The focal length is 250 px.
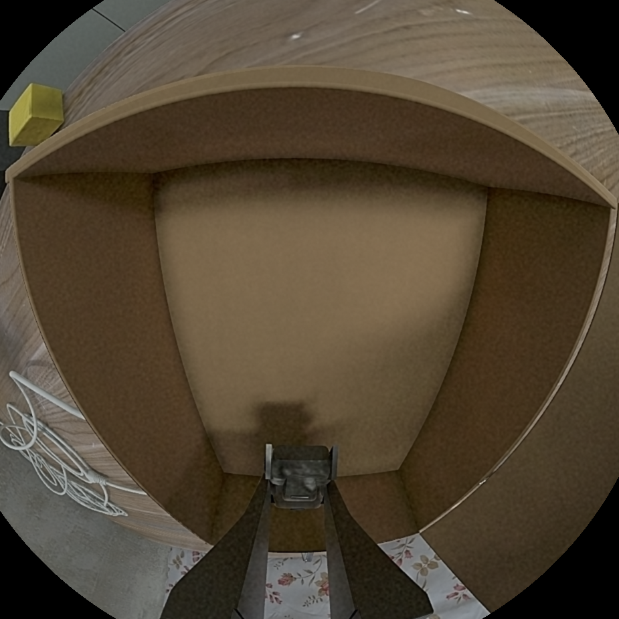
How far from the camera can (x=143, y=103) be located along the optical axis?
1.8 centimetres

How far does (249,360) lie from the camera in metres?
0.111

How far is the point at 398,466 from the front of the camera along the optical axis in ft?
0.535

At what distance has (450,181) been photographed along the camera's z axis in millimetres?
79

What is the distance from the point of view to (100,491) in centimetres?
24.4

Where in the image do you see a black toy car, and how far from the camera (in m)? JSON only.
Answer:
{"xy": [300, 486], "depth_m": 0.082}

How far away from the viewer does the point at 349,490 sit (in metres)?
0.151

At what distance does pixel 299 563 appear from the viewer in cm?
37.0

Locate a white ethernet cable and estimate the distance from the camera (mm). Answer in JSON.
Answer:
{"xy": [65, 405], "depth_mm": 95}

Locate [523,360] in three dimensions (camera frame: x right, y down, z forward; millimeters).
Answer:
(78, 19, 67)

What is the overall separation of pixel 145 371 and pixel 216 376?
0.043 metres

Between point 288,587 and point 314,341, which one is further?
point 288,587

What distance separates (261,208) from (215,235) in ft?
0.066

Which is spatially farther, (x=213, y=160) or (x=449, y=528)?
(x=449, y=528)

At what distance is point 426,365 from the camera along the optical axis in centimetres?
11.7

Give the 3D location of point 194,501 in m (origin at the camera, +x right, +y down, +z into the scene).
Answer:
(-0.061, 0.105, 0.097)

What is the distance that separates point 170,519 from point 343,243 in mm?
467

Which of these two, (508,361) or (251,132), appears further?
(508,361)

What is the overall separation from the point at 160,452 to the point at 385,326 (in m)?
0.110
